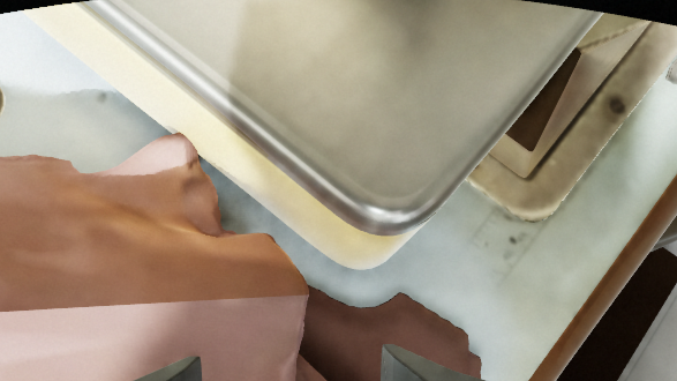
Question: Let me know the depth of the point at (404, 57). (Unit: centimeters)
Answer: ~15.3 cm.

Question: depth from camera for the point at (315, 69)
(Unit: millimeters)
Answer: ~151 mm.

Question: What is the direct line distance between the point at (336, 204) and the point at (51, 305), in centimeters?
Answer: ~7.9 cm.

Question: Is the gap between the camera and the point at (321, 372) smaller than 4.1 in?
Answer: No.

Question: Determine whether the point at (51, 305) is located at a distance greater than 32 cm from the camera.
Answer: No.

